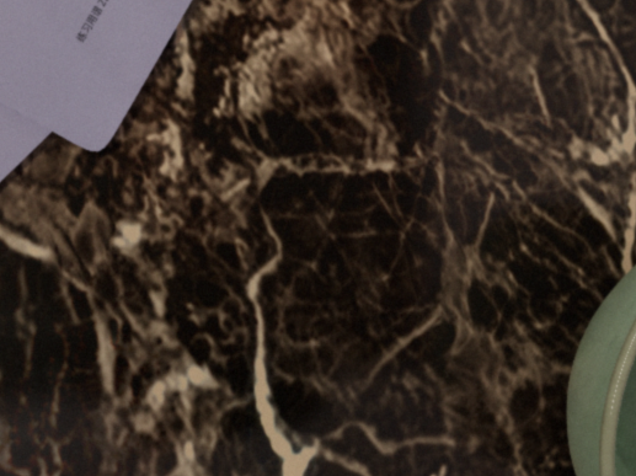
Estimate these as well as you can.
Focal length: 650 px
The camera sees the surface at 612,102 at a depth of 20 cm.
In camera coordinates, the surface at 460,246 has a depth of 20 cm.
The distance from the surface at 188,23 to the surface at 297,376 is 10 cm.
